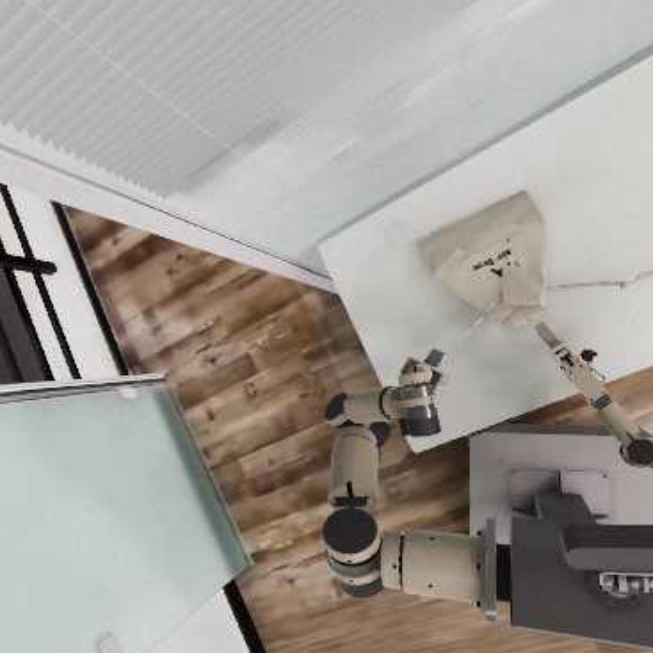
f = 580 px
Which lies at a shorter distance from the camera: the beige cloth drawstring bag at pixel (495, 262) or the surface at (424, 621)?
The beige cloth drawstring bag at pixel (495, 262)

How far from the camera would you say the surface at (612, 109) is? Roughly is fine.
About 1.5 m

distance camera the surface at (616, 609)
Roughly is fine.
About 1.0 m

If I drew a straight line from the beige cloth drawstring bag at pixel (495, 262) to the surface at (616, 609), how long would it be? Roughly is fine.
About 0.8 m

Find the depth of the surface at (456, 563). Roughly is fine.
About 1.1 m

Would you say the surface at (360, 548) lies more than 0.5 m from where the camera is? Write 1 for yes and 0 for no.
1

Has the surface at (214, 353) got more than 5 m of space between it and the camera? Write 1 for yes and 0 for no.
0

Checking: how far is the surface at (429, 515) from my camera right now? Roughly is fine.
About 2.3 m

